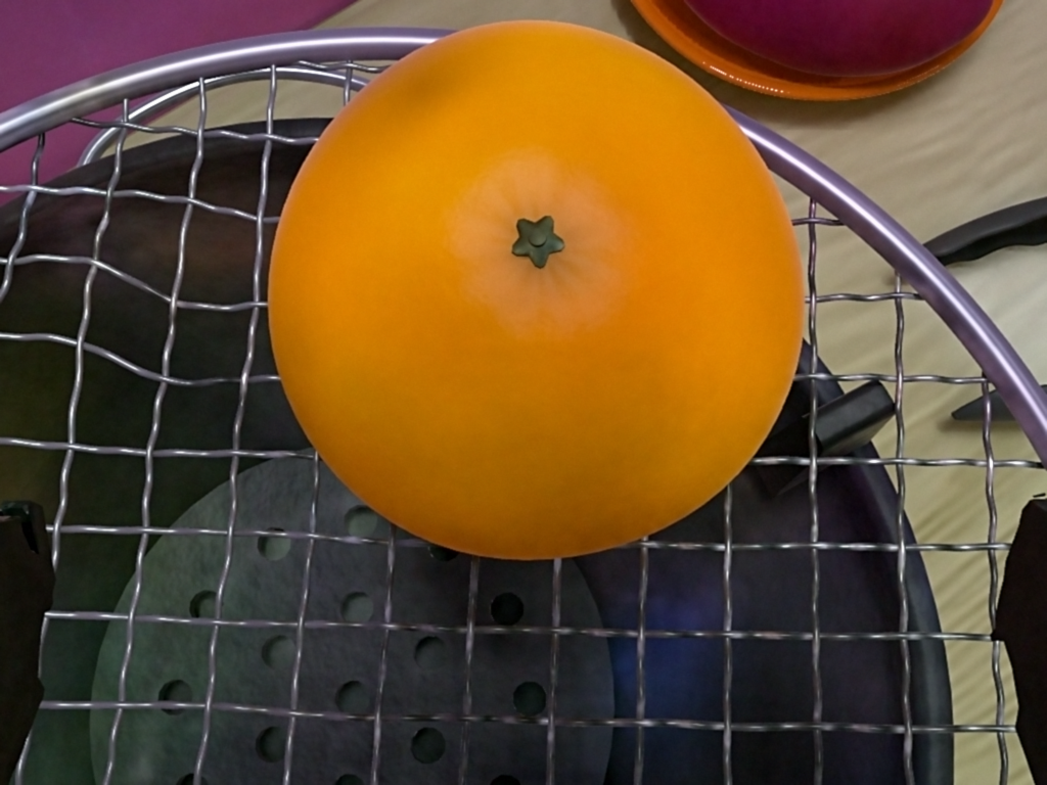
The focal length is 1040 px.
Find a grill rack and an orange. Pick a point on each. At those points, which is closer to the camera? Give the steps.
Grill rack: at (310, 54), depth: about 19.1 cm
Orange: at (431, 268), depth: about 12.3 cm
Comparison: 12.3 < 19.1
Closer to the camera: orange
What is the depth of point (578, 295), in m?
0.122
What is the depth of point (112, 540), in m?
0.253
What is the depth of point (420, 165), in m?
0.125
